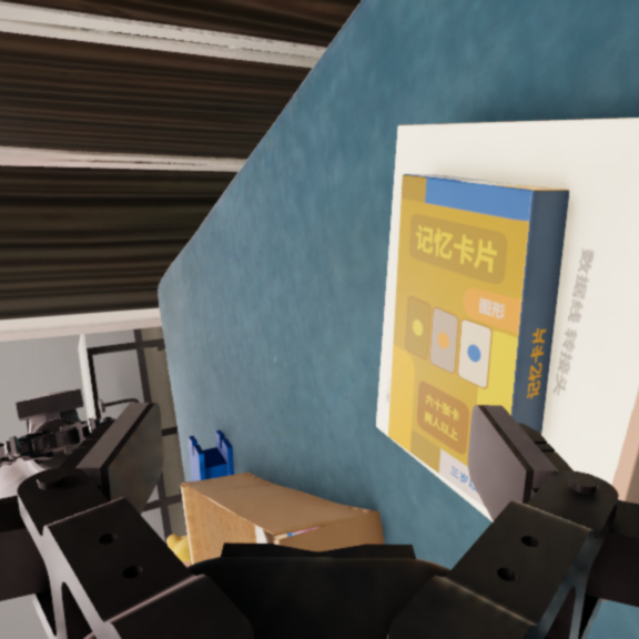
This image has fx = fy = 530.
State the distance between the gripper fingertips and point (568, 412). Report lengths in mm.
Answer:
Roughly 134 millimeters.
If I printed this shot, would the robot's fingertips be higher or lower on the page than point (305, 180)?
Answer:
In the shot, the robot's fingertips appear lower than point (305, 180).
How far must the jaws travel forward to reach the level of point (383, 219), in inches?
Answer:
Something like 11.2 inches.
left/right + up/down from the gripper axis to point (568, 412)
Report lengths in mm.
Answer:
To center point (568, 412) on the tool axis, the gripper moves 109 millimeters to the right and 28 millimeters down.
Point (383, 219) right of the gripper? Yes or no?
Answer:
Yes.
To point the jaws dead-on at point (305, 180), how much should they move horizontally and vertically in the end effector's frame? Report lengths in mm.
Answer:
Move 8 millimeters to the left and 72 millimeters up.
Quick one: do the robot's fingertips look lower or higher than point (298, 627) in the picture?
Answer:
In the picture, the robot's fingertips appear higher than point (298, 627).
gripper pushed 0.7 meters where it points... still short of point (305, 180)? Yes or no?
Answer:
No.
